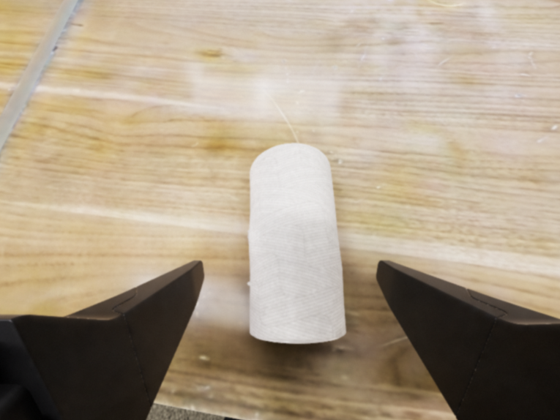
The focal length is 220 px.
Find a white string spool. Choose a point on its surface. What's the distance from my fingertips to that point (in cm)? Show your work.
Where the fingertips would meet: at (289, 271), depth ≈ 10.9 cm
White string spool: at (309, 255), depth ≈ 9.8 cm
Ahead = object depth − fingertip depth = 9.8 − 10.9 = -1.1 cm
Right of the fingertips ≈ 0.8 cm
Down from the fingertips ≈ -0.9 cm
Distance = √(ahead² + right² + down²) = √((-1.1)² + 0.8² + (-0.9)²) = 1.6 cm
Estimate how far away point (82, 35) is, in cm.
21.4
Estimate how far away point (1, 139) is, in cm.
18.3
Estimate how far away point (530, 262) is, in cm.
14.2
